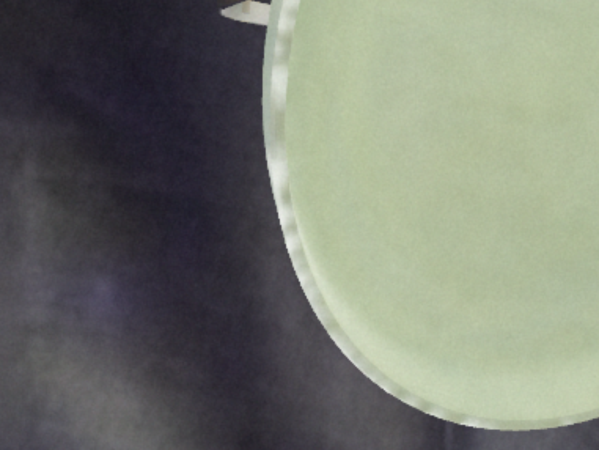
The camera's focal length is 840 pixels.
Question: Given the spot at <472, 335> and the spot at <334, 284>, return the one farther from the camera. Tell me briefly.
Answer: The spot at <472, 335> is further.

Question: Given the spot at <529, 57> and the spot at <549, 370>, return the one farther from the camera. Tell me briefly.
Answer: The spot at <549, 370> is further.

Question: Check whether the distance from the camera to the spot at <525, 230> is below 13 centimeters. Write 1 for yes and 0 for no.
Answer: 0

Question: The spot at <549, 370> and the spot at <525, 230>: distance (cm)? Tell me briefly.
Answer: They're about 4.5 centimeters apart.

Question: I need the actual distance from the spot at <491, 239> to the spot at <334, 284>, not the on-screen one. Use cm. Tell me briefly.
Answer: approx 5.6 centimeters

Question: what depth is the spot at <491, 239> at
Use cm. Tell me briefly.
Answer: I'd say 24.3 centimeters.

